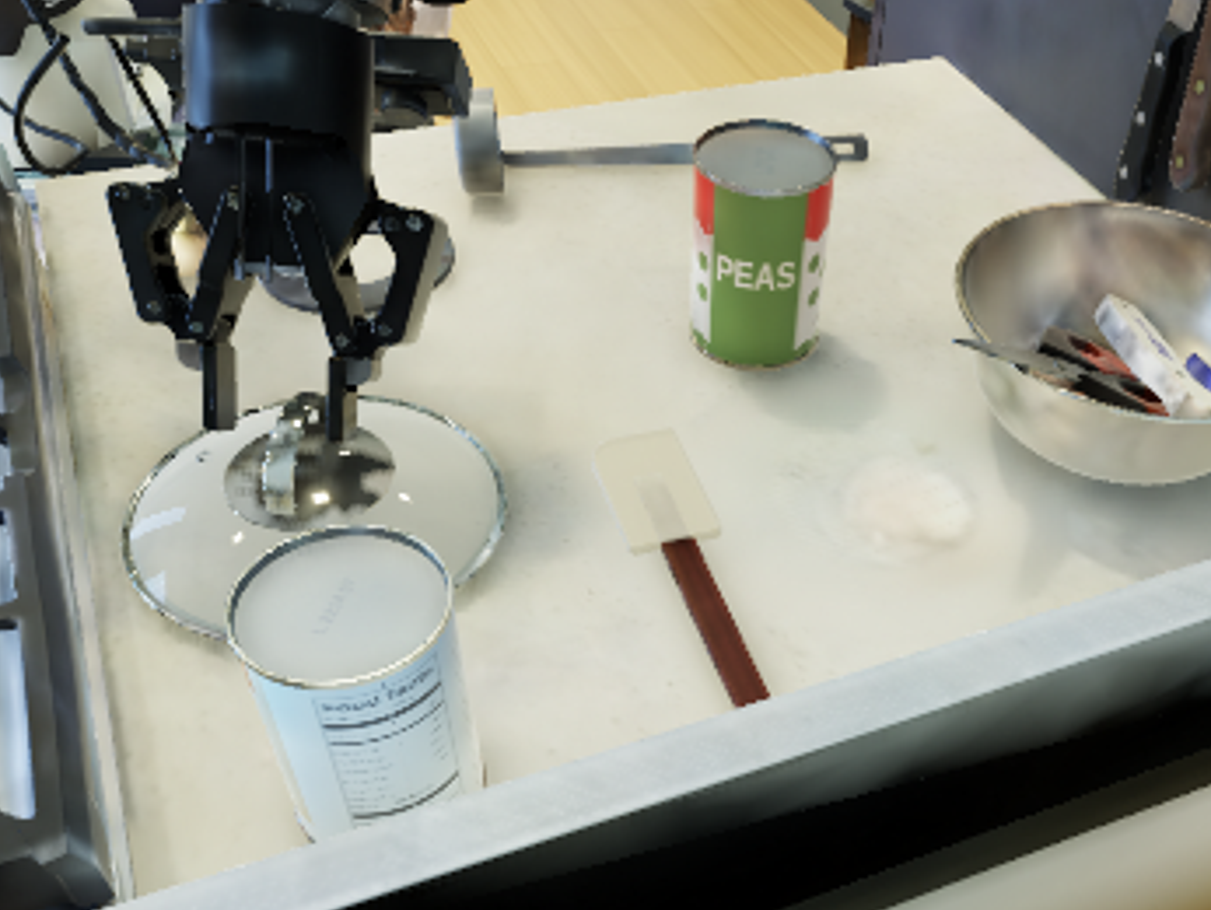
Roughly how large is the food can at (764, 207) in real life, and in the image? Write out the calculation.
Physical span ≈ 13.4 cm
Opposite edges: (761, 370), (767, 119)
Apparent span = √((767 - 761)² + (370 - 119)²) = 251 px
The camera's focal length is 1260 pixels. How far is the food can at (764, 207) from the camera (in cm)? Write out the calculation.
Distance = focal length × physical span / apparent span = 1260 × 13.4 / 251 = 67.3 cm
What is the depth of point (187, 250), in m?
0.729
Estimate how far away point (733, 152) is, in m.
0.665
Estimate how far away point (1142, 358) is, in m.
0.677
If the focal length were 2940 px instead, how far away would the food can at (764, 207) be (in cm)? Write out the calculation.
Distance = focal length × physical span / apparent span = 2940 × 13.4 / 251 = 157.0 cm
